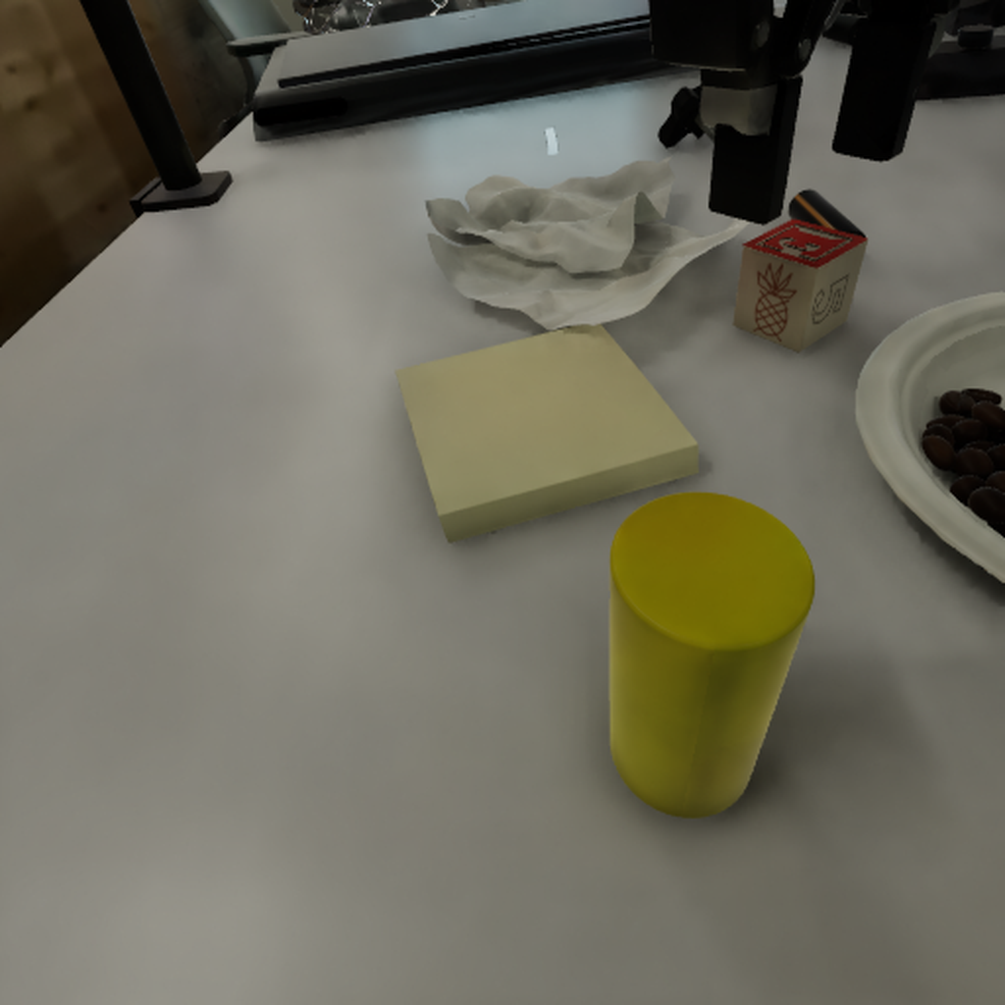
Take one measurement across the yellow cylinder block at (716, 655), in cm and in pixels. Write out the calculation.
Real size ≈ 2.7 cm
Edge pixels: (610, 655), (792, 655)
Size in pixels = 792 - 610 = 182 px
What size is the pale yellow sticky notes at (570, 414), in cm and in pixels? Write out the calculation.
Real size ≈ 7.6 cm
Edge pixels: (420, 457), (657, 390)
Size in pixels = √((657 - 420)² + (457 - 390)²) = 246 px
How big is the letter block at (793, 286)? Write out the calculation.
Real size ≈ 4.3 cm
Edge pixels: (778, 343), (810, 224)
Size in pixels = √((810 - 778)² + (343 - 224)²) = 123 px
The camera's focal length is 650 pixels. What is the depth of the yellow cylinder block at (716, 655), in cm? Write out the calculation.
Depth = focal length × real size / size in pixels = 650 × 2.7 / 182 = 9.6 cm
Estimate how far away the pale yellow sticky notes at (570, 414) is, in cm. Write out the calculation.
Depth = focal length × real size / size in pixels = 650 × 7.6 / 246 = 20.1 cm
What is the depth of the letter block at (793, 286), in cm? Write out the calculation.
Depth = focal length × real size / size in pixels = 650 × 4.3 / 123 = 22.7 cm
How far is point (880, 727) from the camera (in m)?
0.134
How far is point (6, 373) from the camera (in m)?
0.289
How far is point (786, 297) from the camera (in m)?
0.223
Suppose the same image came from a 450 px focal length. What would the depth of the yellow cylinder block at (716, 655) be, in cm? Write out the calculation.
Depth = focal length × real size / size in pixels = 450 × 2.7 / 182 = 6.7 cm
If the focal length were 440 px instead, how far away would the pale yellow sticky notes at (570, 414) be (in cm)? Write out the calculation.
Depth = focal length × real size / size in pixels = 440 × 7.6 / 246 = 13.6 cm
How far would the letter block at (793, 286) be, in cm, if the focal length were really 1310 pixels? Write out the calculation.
Depth = focal length × real size / size in pixels = 1310 × 4.3 / 123 = 45.8 cm
